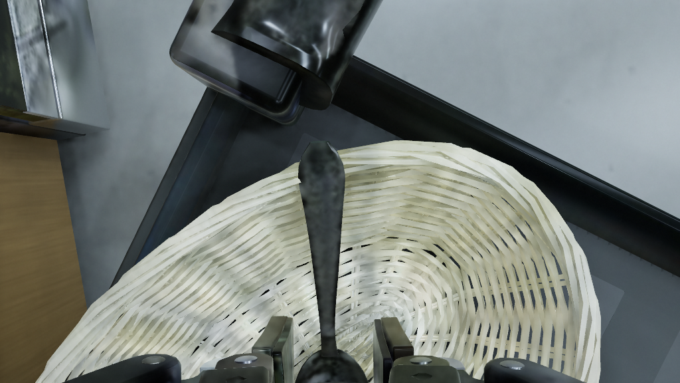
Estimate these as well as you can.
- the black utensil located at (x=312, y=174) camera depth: 20.2 centimeters
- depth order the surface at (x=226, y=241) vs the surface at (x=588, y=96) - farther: The surface at (x=588, y=96)
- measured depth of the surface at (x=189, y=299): 23.1 centimeters
